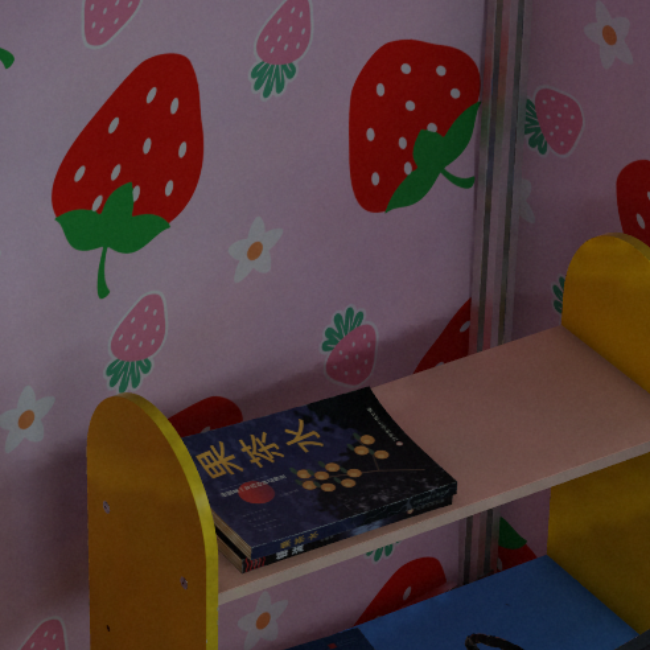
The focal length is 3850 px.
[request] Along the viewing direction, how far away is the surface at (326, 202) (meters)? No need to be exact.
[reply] 3.5
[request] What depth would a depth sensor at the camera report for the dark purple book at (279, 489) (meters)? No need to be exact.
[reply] 3.2
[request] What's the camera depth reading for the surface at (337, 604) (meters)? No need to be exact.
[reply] 3.8
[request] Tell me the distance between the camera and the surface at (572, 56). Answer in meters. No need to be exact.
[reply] 3.5
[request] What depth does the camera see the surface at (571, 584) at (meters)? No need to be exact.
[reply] 3.6
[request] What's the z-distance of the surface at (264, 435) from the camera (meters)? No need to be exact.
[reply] 3.3
